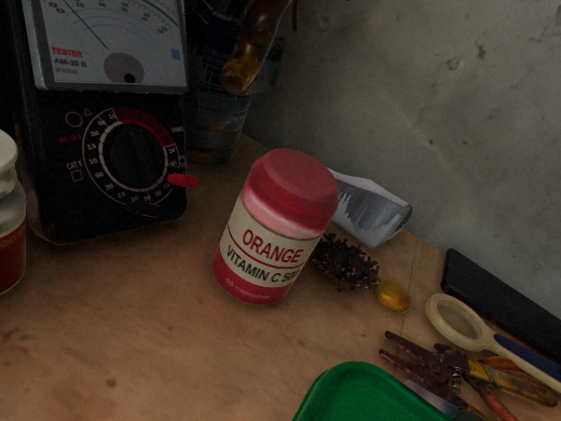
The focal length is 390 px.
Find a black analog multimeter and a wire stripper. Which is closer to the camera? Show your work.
Black analog multimeter: pixel (77, 41), depth ≈ 21.4 cm
Wire stripper: pixel (435, 378), depth ≈ 29.5 cm
Comparison: 21.4 < 29.5
Closer: black analog multimeter
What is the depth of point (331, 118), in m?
0.453
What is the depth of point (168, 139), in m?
0.277
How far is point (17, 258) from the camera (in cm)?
20.4
